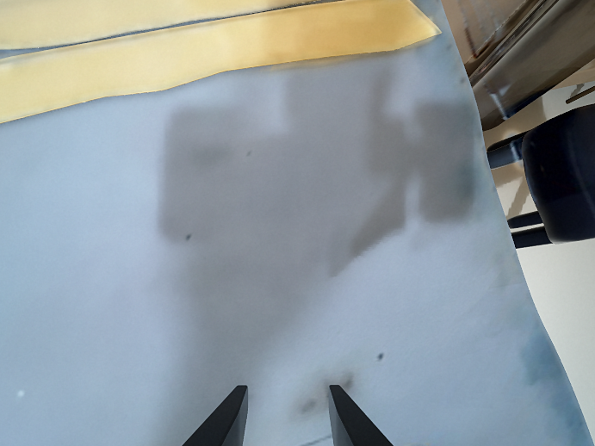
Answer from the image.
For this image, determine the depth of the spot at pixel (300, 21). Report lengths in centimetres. 14.1 centimetres
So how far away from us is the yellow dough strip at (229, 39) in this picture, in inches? 5.3 inches
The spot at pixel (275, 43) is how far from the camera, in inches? 5.4 inches
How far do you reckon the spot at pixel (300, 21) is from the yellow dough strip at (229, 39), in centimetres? 5.0 centimetres
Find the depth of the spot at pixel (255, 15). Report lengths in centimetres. 13.7 centimetres
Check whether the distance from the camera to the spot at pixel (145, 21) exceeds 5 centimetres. yes
